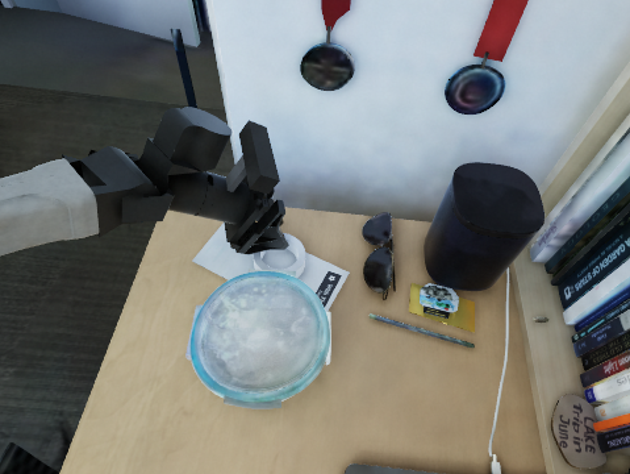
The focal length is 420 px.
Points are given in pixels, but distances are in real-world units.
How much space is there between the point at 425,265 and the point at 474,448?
0.262 m

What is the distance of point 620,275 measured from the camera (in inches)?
19.03

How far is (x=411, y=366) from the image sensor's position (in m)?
0.570

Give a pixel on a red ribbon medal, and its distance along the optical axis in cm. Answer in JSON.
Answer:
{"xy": [483, 86], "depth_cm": 58.0}

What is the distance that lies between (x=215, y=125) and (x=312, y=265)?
0.259 meters

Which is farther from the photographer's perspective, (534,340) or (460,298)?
(460,298)

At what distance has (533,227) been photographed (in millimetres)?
508

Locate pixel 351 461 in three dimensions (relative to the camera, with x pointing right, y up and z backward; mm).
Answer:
(47, -268, -506)

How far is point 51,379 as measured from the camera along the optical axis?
131.3cm

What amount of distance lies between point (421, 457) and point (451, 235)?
280mm

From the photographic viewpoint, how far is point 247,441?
0.518 meters

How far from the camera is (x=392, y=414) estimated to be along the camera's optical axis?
21.11 inches

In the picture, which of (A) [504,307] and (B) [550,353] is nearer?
(B) [550,353]

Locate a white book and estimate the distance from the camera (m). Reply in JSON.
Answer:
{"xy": [606, 286], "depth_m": 0.506}

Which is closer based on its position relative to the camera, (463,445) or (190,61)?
(463,445)

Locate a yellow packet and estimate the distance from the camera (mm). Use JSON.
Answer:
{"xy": [459, 320], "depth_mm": 606}

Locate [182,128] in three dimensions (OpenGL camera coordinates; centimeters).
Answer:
(-13.3, 11.2, -45.3)

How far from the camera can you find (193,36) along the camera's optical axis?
7.232 ft

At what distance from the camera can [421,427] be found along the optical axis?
52.8 centimetres

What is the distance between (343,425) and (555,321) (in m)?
0.341
